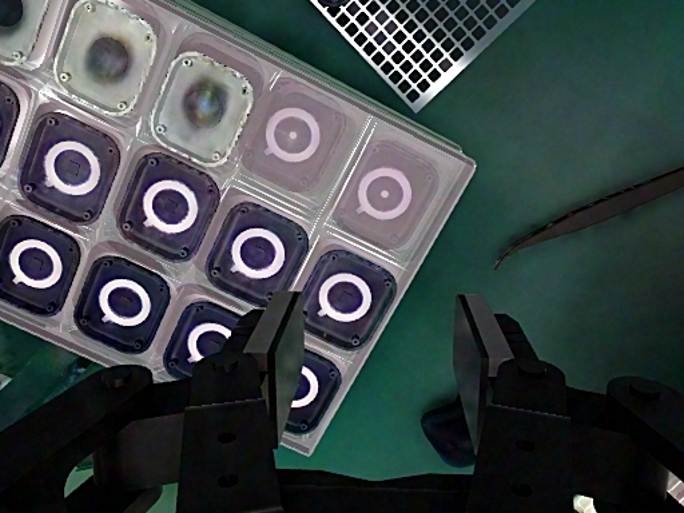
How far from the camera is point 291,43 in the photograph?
10.72 inches

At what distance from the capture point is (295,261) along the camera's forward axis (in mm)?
262

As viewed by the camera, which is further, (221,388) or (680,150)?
(680,150)

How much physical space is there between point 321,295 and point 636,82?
6.89 inches

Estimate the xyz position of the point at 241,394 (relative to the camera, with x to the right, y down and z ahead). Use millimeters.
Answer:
(-17, 24, 105)

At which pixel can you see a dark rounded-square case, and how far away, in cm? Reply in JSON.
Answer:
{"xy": [273, 258], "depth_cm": 26.4}

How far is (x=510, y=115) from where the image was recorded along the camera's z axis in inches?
10.90

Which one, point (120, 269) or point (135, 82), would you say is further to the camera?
point (120, 269)

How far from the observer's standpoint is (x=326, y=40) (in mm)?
271

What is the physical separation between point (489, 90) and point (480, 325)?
0.567 feet

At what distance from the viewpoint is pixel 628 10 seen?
10.11 inches

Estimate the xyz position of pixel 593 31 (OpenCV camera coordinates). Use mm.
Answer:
(114, -102, 261)

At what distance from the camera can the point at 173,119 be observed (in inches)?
9.68

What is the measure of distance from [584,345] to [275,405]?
23.9 centimetres

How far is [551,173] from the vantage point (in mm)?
285

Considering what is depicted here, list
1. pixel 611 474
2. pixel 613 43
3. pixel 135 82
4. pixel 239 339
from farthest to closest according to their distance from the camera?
pixel 613 43, pixel 135 82, pixel 239 339, pixel 611 474

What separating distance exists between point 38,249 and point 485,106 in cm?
21.4

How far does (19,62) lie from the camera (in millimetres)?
238
